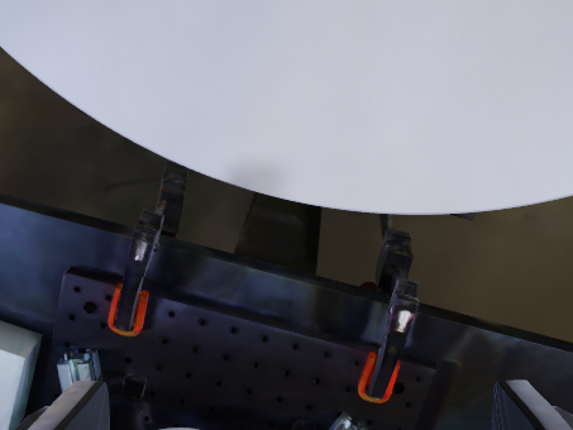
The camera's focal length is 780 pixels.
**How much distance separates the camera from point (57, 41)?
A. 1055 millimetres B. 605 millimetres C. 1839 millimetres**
B

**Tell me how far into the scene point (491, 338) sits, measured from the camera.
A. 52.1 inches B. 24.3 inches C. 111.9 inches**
B

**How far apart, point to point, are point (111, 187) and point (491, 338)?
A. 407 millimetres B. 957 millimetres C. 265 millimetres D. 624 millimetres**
B

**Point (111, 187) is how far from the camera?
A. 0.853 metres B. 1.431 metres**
B

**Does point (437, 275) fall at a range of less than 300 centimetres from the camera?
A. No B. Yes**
B

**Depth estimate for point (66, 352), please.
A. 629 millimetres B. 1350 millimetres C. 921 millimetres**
A

